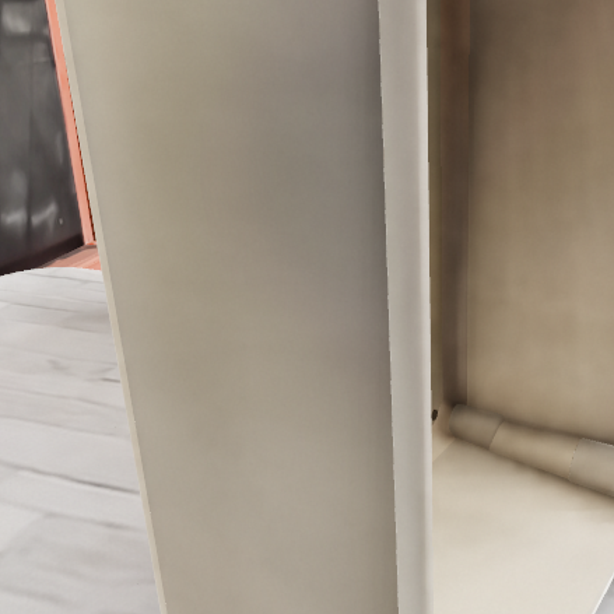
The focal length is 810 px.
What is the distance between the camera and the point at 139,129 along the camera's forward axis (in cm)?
13.8

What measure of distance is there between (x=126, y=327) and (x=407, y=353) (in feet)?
0.225

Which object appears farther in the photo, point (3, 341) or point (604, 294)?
point (3, 341)

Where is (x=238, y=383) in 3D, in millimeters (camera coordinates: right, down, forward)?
(-12, 13, 144)

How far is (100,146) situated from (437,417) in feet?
0.635

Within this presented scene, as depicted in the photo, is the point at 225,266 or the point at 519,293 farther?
the point at 519,293

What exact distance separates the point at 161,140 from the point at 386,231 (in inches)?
1.87

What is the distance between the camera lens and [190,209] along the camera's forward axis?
0.136 meters

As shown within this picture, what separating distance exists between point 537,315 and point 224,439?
0.161 metres

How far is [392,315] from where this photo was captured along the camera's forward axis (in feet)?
0.367

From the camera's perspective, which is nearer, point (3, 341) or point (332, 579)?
point (332, 579)

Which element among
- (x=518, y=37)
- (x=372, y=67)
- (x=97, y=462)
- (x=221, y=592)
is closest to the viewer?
(x=372, y=67)

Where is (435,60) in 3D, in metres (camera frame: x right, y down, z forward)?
(0.041, -0.079, 0.258)

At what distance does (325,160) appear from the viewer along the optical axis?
114 millimetres

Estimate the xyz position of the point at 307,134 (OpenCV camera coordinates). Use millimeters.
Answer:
(0, -24, 115)

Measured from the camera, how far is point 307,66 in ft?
0.364

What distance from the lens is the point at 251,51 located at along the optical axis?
0.382 ft

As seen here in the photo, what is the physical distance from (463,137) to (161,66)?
16.3 cm

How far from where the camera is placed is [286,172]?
0.120 m

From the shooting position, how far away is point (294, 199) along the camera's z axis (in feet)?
0.395

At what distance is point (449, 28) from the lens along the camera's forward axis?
0.851ft

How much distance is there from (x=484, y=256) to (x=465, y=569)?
10.6 cm

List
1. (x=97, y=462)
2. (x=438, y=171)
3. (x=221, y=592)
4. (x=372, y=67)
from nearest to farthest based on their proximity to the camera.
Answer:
(x=372, y=67) → (x=221, y=592) → (x=438, y=171) → (x=97, y=462)
